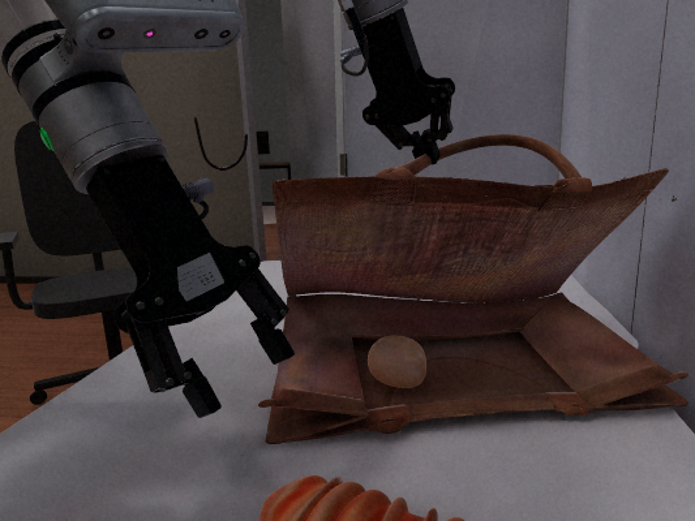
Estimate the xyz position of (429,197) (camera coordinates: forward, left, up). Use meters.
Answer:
(0.441, -0.074, 0.057)

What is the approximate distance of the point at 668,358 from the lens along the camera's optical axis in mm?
488

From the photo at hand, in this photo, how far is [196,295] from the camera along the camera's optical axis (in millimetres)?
287

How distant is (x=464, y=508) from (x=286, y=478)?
0.416 feet

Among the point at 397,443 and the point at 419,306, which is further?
the point at 419,306

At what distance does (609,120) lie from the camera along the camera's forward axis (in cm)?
65.8

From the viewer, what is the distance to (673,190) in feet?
1.584

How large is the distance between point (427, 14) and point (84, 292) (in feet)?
5.101

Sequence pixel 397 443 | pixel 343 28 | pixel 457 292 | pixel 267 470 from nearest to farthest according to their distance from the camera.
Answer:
pixel 267 470, pixel 397 443, pixel 457 292, pixel 343 28

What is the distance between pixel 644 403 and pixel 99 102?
466 mm

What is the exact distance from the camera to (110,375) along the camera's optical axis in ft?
1.772

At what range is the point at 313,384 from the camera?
0.443 meters

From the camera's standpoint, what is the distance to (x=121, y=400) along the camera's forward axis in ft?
1.591

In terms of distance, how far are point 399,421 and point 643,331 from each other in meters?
0.333

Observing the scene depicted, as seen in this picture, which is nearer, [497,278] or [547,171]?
[497,278]

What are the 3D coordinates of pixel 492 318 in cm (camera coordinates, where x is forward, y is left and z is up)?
(60.9, -18.0, -7.2)

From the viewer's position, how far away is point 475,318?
0.611 m
